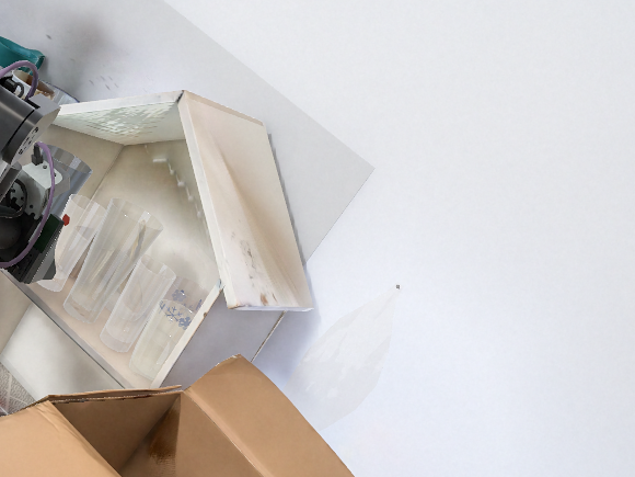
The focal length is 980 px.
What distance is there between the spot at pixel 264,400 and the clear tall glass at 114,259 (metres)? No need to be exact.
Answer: Approx. 0.3 meters
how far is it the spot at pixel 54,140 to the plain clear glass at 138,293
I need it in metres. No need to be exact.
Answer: Approx. 0.3 meters
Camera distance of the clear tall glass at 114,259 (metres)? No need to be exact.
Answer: Approx. 1.4 meters
